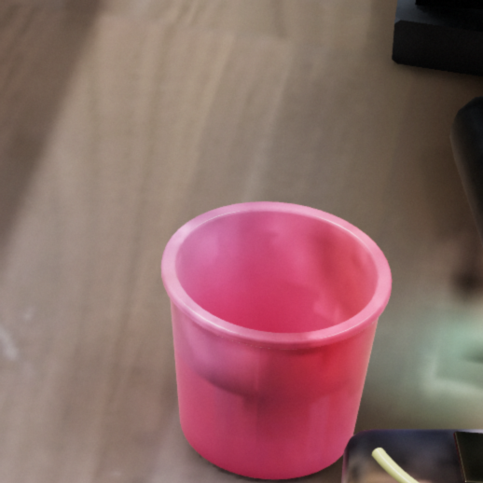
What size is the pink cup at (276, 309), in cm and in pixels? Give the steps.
Real span ≈ 8.2 cm
Endpoints: (276, 202), (276, 479)
Span in the image = 479 - 202 = 277 px
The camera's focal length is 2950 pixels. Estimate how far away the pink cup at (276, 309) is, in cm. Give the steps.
Depth = focal length · real span / span in the image = 2950 · 8.2 / 277 = 87.3 cm
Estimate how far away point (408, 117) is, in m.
1.00
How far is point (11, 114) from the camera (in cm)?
98.0
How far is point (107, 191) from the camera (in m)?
0.95
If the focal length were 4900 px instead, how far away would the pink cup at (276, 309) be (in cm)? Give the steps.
Depth = focal length · real span / span in the image = 4900 · 8.2 / 277 = 145.1 cm
